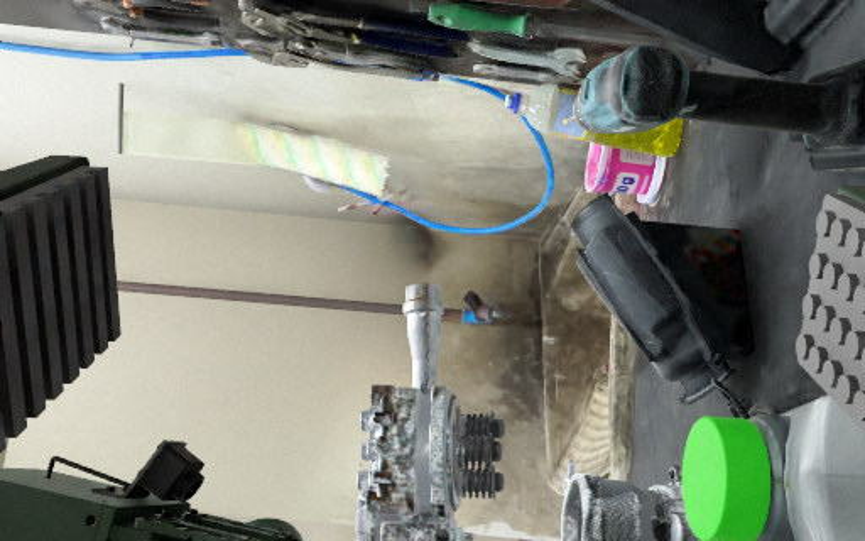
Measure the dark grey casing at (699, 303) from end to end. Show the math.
True size ≈ 16.8 cm
Edges: (629, 213), (743, 360)
Apparent size = √((743 - 629)² + (360 - 213)²) = 186 px
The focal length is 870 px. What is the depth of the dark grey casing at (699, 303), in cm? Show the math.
Distance = focal length × true size / apparent size = 870 × 16.8 / 186 = 78.6 cm
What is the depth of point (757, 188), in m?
0.800
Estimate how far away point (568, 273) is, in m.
1.677
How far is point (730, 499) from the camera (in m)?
0.280
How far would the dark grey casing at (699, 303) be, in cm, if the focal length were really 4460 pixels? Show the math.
Distance = focal length × true size / apparent size = 4460 × 16.8 / 186 = 402.8 cm
